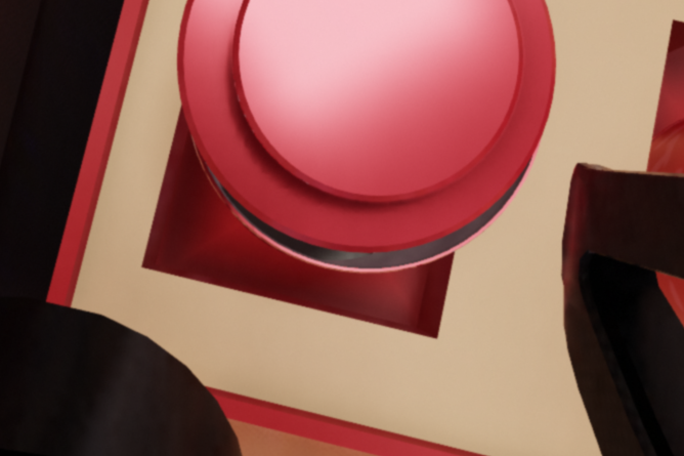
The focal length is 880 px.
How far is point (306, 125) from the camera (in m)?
0.202
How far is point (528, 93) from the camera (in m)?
0.219
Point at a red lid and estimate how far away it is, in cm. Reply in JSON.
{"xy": [337, 87], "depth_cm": 20.2}
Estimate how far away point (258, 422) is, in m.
0.280
